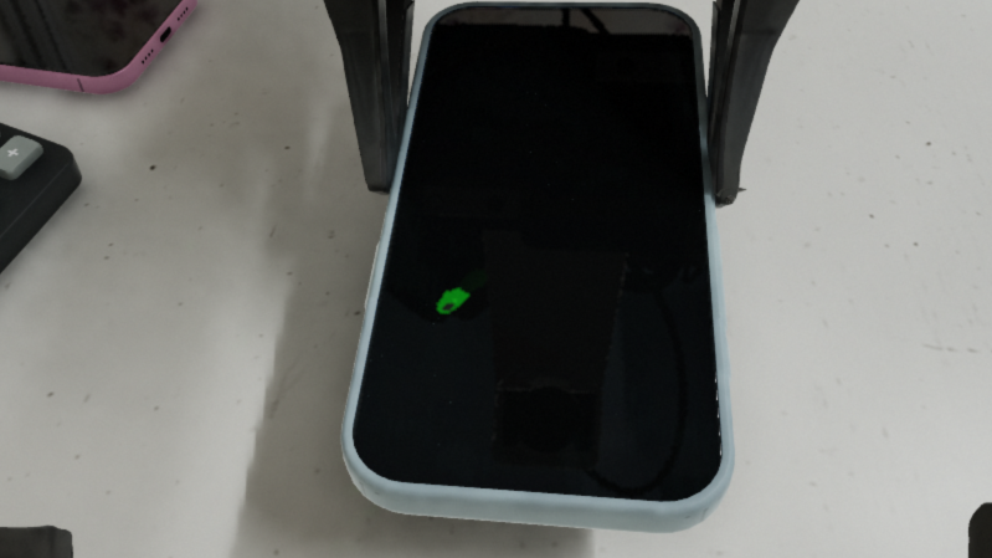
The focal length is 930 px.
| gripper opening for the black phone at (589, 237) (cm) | 7.0 |
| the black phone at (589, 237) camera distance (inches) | 8.1 |
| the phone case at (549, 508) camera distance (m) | 0.168 |
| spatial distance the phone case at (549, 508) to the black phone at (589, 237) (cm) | 6.5 |
